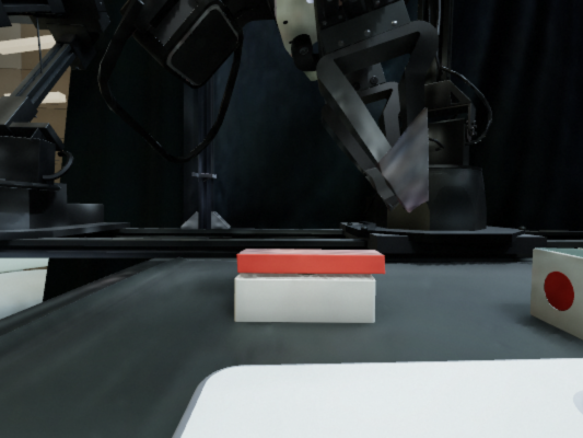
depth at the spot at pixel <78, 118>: 60 centimetres
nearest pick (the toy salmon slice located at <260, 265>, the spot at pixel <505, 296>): The toy salmon slice located at <260, 265>
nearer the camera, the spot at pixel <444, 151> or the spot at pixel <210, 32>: The spot at pixel <210, 32>
